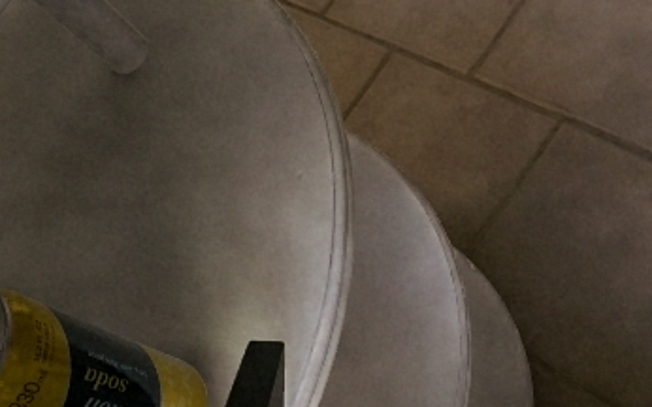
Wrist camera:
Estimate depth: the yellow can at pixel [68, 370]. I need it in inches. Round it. approximately 13 in
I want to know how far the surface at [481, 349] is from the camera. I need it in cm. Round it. approximately 92 cm
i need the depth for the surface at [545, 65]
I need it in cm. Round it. approximately 113 cm
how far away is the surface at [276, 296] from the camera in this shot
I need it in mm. approximately 431 mm
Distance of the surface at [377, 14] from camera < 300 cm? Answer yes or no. yes
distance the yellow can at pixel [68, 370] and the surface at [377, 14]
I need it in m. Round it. approximately 1.06 m
